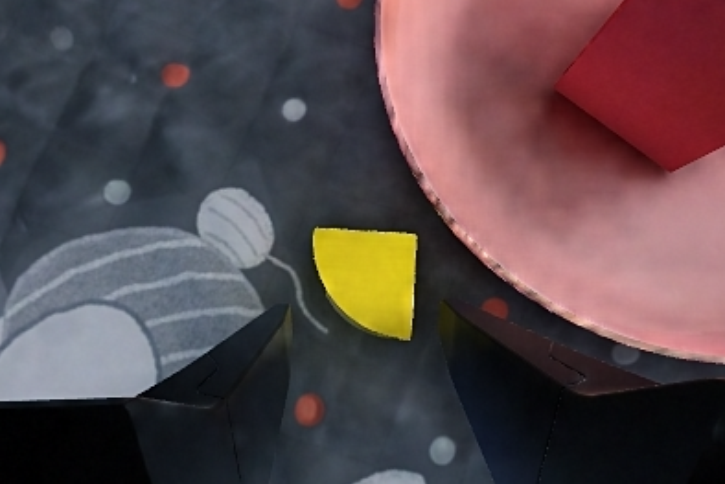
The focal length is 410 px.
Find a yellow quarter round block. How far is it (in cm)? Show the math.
Position in the image: (361, 273)
Edge pixels: (360, 329), (365, 230)
Span in pixels = √((365 - 360)² + (329 - 230)²) = 99 px
Actual span ≈ 2.7 cm
Distance from the camera = focal length · actual span / span in pixels = 410 · 2.7 / 99 = 11.2 cm
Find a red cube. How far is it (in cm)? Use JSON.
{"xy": [713, 28], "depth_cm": 10.0}
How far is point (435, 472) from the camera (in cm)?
13.1
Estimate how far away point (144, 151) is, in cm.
14.4
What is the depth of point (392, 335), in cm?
10.9
